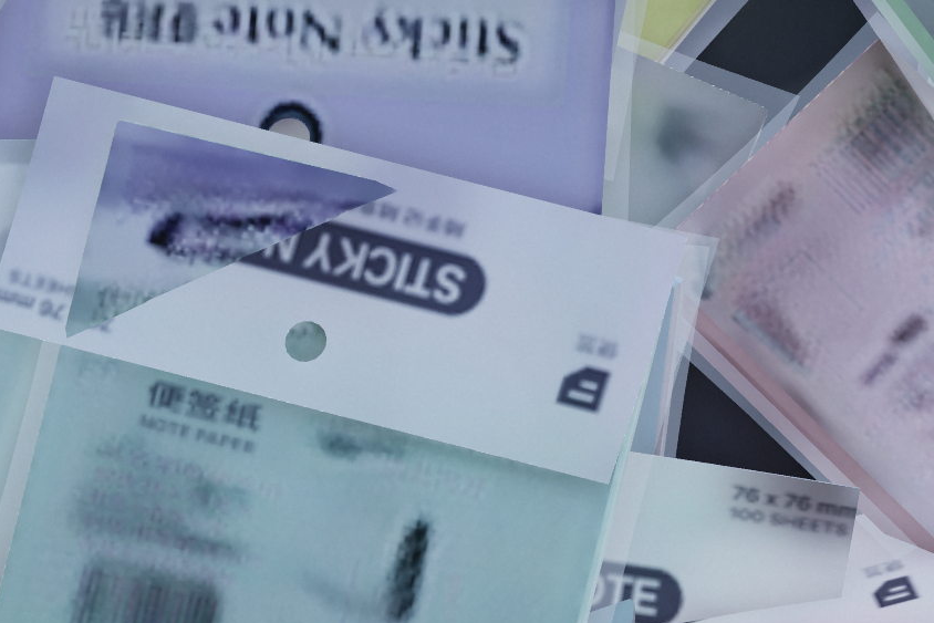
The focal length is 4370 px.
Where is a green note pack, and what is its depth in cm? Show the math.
Location: (431, 546)
Opposite edges: (31, 386), (631, 536)
Size in pixels = sqrt((631 - 31)**2 + (536 - 386)**2) = 618 px
True size ~ 8.3 cm
Distance = focal length * true size / size in pixels = 4370 * 8.3 / 618 = 58.7 cm
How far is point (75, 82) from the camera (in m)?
0.595
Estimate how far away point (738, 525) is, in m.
0.589
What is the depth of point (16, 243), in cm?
59.4
